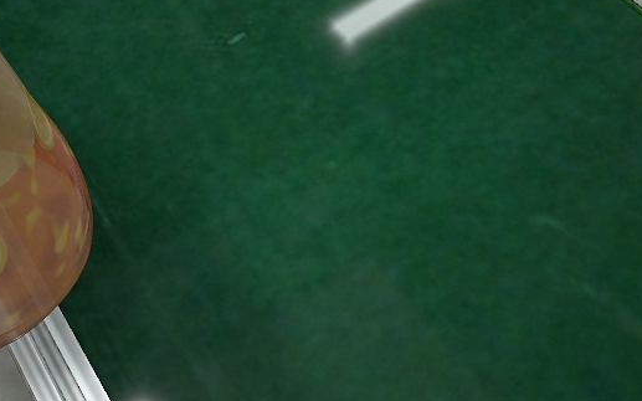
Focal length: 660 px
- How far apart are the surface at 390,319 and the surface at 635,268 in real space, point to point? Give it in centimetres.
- About 8.3 cm, straight-line.
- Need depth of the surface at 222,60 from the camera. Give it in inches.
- Somewhere near 10.3 in.
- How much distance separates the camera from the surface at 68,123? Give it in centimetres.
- Approximately 24.5 cm.
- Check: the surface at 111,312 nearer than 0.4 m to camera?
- yes
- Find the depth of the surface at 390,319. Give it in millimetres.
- About 204 mm from the camera.
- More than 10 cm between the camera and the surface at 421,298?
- yes
